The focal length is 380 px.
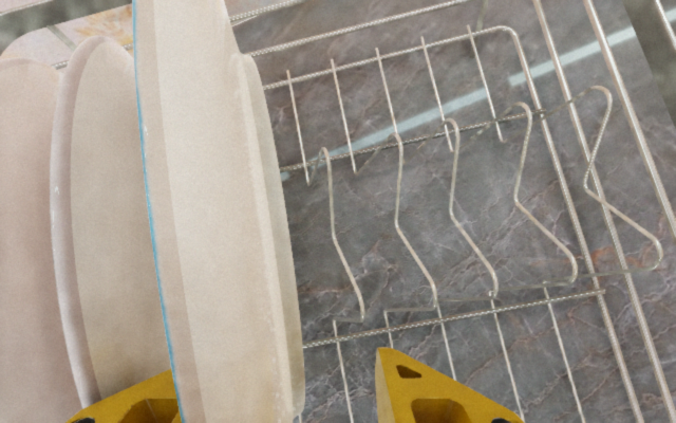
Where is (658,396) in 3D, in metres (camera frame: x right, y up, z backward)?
(0.185, -0.106, -0.219)

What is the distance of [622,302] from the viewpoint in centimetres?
23.0

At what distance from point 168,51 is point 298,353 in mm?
75

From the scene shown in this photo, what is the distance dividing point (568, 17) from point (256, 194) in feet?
0.96

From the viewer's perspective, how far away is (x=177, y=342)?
0.05 metres

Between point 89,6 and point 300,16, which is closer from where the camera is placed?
point 89,6

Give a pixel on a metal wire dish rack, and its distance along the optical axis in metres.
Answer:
(662, 384), 0.173 metres

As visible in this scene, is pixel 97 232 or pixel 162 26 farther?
pixel 97 232

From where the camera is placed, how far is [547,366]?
0.23m

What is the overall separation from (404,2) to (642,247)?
23.2 cm

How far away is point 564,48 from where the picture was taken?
26.2 cm

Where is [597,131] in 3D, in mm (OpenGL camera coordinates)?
(171, 52, -250)

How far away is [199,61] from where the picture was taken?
0.07m

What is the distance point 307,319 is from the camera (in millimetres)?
253

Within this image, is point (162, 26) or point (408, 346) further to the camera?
point (408, 346)

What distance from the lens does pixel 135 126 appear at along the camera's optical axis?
11.8 centimetres

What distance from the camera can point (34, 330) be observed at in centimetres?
10.5

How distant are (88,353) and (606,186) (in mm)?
281
